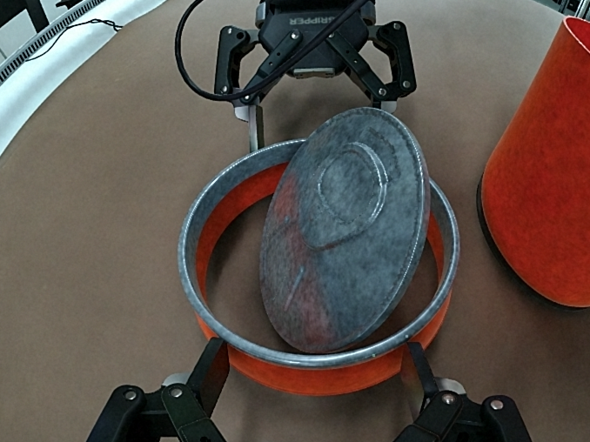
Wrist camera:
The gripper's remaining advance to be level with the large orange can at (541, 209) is 3.7 cm.
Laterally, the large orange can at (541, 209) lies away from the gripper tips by 14.5 cm right.
